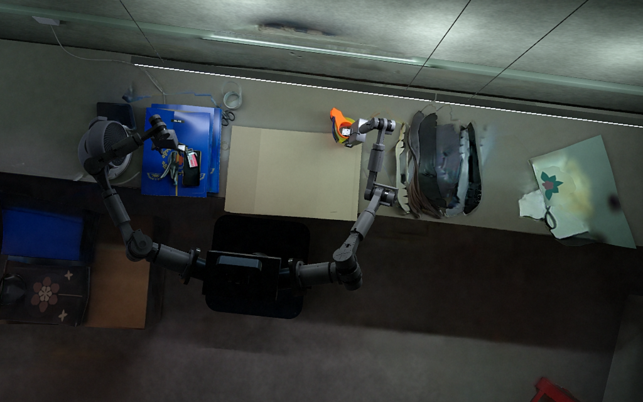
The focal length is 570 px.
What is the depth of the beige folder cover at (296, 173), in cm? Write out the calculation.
Actual size ≈ 58.1 cm
Opposite edges: (228, 168), (353, 178)
Size in pixels = √((353 - 228)² + (178 - 168)²) = 125 px
Distance from the camera = focal length · actual size / size in pixels = 570 · 58.1 / 125 = 264.9 cm
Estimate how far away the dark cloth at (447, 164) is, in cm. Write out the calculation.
Actual size ≈ 35.3 cm
Opposite edges: (445, 197), (450, 123)
Size in pixels = √((450 - 445)² + (197 - 123)²) = 74 px
Distance from the camera = focal length · actual size / size in pixels = 570 · 35.3 / 74 = 271.9 cm
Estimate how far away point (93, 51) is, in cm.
268.2
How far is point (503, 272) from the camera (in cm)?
344.9
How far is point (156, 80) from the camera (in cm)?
268.1
